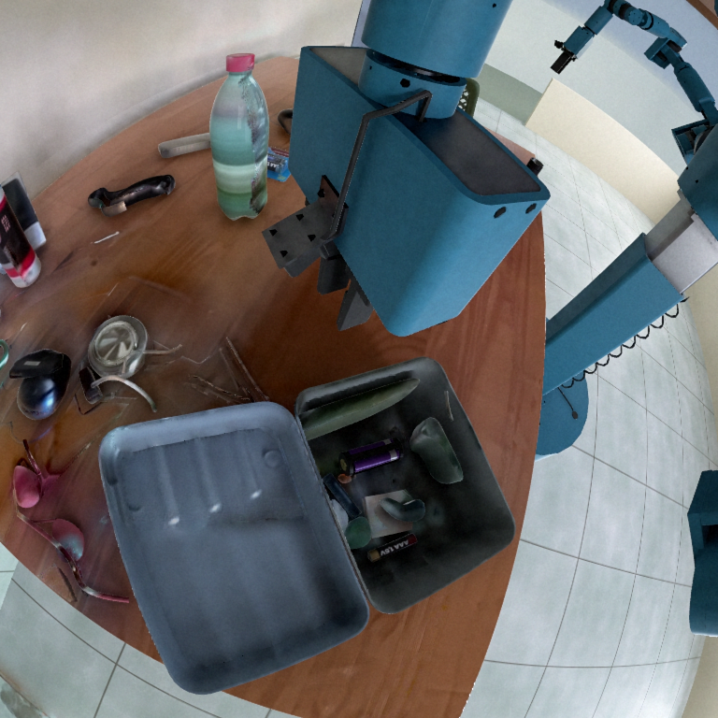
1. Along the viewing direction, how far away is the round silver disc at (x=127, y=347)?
About 28 centimeters
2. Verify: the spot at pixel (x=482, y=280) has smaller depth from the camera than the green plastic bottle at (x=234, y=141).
Yes
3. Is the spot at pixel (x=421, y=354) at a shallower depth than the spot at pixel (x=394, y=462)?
No
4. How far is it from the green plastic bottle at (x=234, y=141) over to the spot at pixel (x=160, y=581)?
About 40 centimeters
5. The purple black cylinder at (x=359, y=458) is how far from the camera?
About 28 centimeters
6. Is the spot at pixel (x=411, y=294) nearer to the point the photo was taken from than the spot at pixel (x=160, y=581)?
Yes
